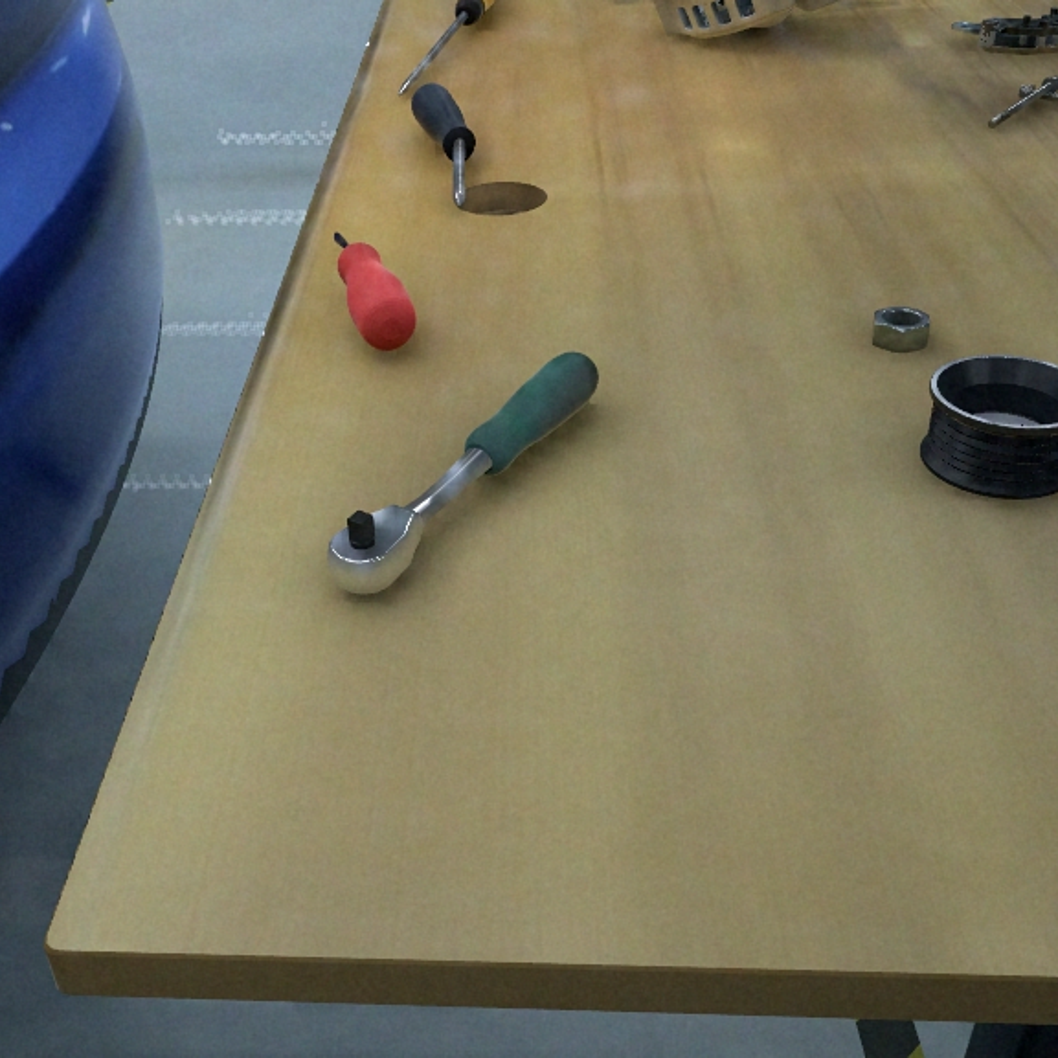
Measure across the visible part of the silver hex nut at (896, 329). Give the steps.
Physical size ≈ 2.3 cm
Edge pixels: (872, 329), (929, 329)
Size in the image = 929 - 872 = 57 px
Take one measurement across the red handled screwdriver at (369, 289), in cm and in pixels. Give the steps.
Physical size ≈ 2.5 cm
Edge pixels: (347, 299), (398, 277)
Size in the image = √((398 - 347)² + (299 - 277)²) = 56 px
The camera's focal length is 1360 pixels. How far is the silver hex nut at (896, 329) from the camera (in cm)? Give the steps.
Distance from the camera = focal length × physical size / size in the image = 1360 × 2.3 / 57 = 54.9 cm
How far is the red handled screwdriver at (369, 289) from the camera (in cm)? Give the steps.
Distance from the camera = focal length × physical size / size in the image = 1360 × 2.5 / 56 = 60.7 cm
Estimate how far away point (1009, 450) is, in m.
0.470
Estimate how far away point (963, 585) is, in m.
0.442
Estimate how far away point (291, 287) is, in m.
0.673
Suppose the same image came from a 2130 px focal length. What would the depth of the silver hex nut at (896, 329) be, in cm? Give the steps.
Distance from the camera = focal length × physical size / size in the image = 2130 × 2.3 / 57 = 85.9 cm
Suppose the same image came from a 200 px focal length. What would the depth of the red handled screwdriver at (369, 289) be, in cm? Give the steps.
Distance from the camera = focal length × physical size / size in the image = 200 × 2.5 / 56 = 8.9 cm
